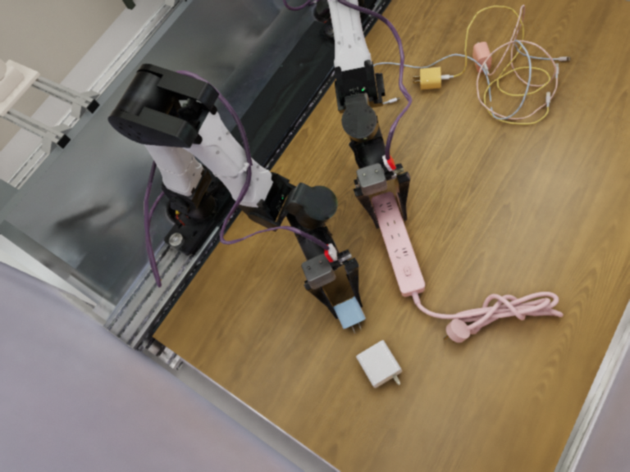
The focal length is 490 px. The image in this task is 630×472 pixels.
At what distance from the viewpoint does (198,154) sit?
0.701 meters

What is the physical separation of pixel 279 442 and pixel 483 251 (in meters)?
0.497

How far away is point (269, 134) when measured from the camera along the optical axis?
1095 mm

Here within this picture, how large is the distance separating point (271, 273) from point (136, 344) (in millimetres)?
300

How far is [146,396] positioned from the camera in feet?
2.116

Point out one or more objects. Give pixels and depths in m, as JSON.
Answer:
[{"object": "blue plug", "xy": [352, 317], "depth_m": 0.851}, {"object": "pink power strip", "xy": [405, 268], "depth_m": 0.868}, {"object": "yellow plug", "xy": [426, 79], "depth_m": 1.033}, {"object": "white plug", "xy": [372, 360], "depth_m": 0.812}]

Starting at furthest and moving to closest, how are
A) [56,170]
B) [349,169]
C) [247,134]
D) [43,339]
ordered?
[56,170] > [247,134] > [349,169] > [43,339]

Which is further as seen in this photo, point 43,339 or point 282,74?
point 282,74

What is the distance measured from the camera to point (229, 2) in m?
1.317

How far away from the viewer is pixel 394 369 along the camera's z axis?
0.799m

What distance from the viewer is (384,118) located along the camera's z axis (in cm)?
104.9

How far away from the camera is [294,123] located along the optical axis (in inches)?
43.31

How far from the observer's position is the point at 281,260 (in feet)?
3.155

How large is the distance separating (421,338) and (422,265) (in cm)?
13.4

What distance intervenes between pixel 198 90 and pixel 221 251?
418 mm

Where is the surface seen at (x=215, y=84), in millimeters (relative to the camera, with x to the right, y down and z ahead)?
(-244, -371, 1200)

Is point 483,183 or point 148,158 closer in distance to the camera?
point 483,183

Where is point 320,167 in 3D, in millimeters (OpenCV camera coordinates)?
(11, -144, 1033)
